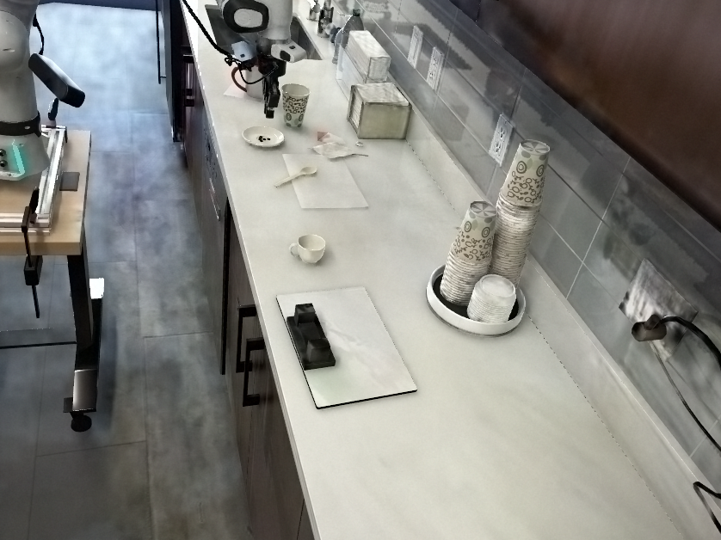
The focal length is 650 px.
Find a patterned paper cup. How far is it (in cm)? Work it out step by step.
Position in the image: (300, 93)
Edge pixels: (295, 83), (295, 128)
Span in the image = 128 - 83 = 45 px
Real span ≈ 13.4 cm
Distance from the camera = focal length · real span / span in the image = 650 · 13.4 / 45 = 193.6 cm
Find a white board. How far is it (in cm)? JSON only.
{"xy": [349, 383], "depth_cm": 119.3}
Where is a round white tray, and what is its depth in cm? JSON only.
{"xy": [452, 312], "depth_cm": 136.0}
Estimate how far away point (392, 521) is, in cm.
99.4
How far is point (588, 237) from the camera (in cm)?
127.5
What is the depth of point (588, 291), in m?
1.288
